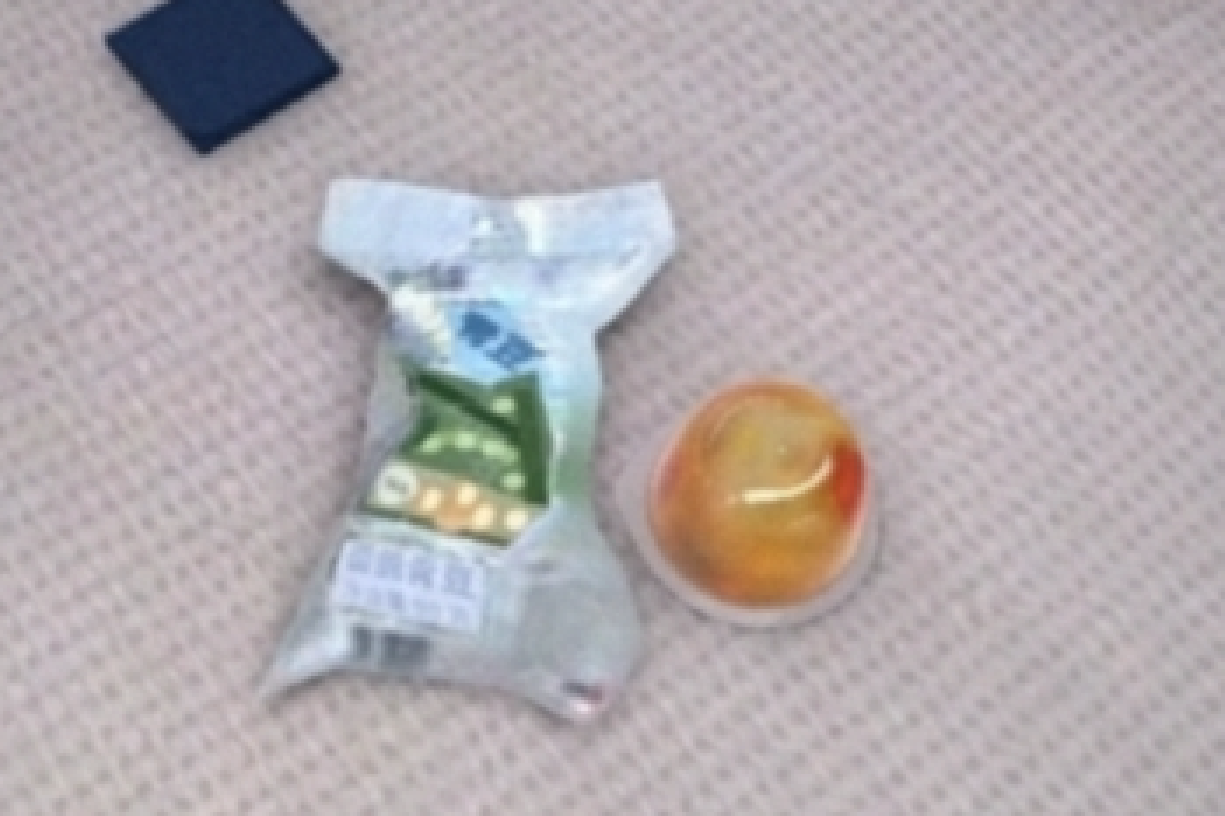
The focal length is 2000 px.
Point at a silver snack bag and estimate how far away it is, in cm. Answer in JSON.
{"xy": [460, 597], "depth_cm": 65.0}
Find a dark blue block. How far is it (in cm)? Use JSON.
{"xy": [236, 71], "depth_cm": 75.8}
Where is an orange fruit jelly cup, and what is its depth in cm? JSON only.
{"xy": [778, 516], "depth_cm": 64.1}
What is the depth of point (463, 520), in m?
0.653
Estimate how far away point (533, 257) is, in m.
0.702
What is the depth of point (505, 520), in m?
0.657
